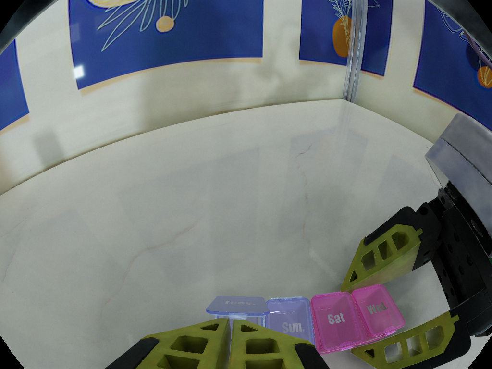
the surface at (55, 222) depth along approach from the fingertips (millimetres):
97
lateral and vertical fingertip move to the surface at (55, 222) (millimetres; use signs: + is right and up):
(-246, 2)
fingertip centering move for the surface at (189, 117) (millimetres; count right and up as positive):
(-124, 174)
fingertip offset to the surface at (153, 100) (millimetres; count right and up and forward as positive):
(-187, 204, 307)
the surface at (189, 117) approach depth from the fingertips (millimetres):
369
